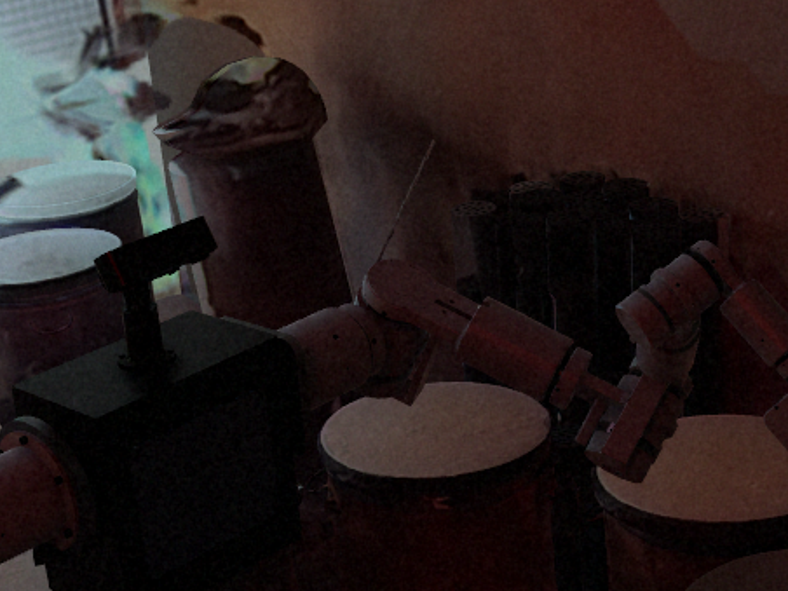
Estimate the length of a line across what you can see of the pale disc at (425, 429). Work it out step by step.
Actual size ≈ 38.5 cm
Endpoints: (322, 429), (548, 429)
Apparent size = 548 - 322 = 226 px
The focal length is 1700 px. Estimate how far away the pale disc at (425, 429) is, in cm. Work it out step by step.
Depth = focal length * actual size / apparent size = 1700 * 38.5 / 226 = 289.6 cm
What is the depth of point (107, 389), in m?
1.97
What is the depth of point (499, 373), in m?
2.23
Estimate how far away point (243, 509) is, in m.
2.09
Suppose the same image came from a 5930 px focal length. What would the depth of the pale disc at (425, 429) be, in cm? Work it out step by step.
Depth = focal length * actual size / apparent size = 5930 * 38.5 / 226 = 1010.2 cm
